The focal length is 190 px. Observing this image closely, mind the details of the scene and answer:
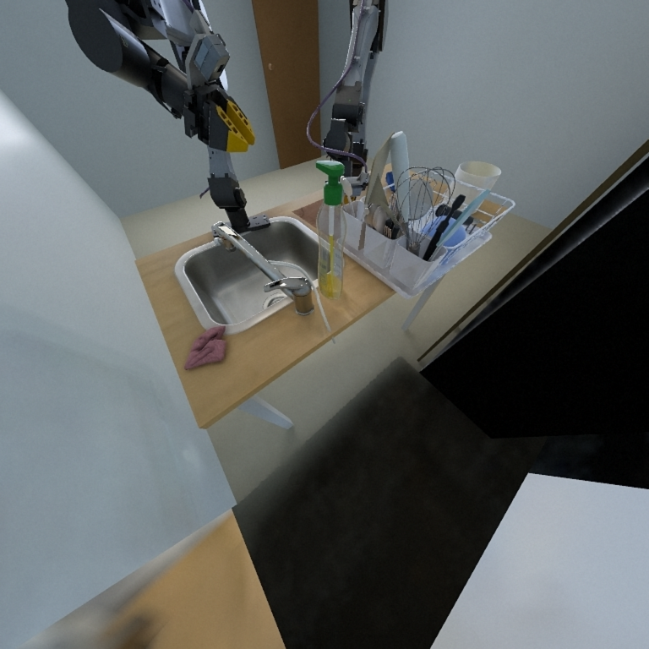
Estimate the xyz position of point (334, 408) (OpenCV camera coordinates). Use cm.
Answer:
(6.1, 52.8, 119.7)

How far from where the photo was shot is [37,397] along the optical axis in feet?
1.607

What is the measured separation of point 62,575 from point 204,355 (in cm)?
46.4

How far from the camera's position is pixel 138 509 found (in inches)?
21.26

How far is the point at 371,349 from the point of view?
1411 mm

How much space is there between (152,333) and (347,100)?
1.593m

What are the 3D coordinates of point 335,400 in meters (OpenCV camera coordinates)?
(0.068, 0.485, 1.224)

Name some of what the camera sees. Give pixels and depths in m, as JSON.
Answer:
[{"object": "chrome faucet spout", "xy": [244, 246], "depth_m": 0.437}, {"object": "clear soap bottle", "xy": [332, 275], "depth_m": 0.431}, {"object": "beige turner", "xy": [375, 174], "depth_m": 0.339}, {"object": "wire whisk", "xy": [413, 248], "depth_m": 0.416}]

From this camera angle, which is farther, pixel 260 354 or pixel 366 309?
pixel 366 309

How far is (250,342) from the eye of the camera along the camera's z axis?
0.443m

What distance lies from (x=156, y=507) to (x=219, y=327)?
0.636 m

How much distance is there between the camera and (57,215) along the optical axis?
3.696 feet

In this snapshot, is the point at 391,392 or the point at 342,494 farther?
the point at 391,392

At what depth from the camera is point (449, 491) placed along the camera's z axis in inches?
38.58

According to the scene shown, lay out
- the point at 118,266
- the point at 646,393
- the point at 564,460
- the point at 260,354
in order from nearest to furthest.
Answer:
the point at 260,354, the point at 646,393, the point at 564,460, the point at 118,266

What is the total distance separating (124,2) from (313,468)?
1.480m

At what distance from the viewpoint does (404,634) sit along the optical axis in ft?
2.470

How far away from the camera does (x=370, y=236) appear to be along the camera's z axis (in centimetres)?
49.4
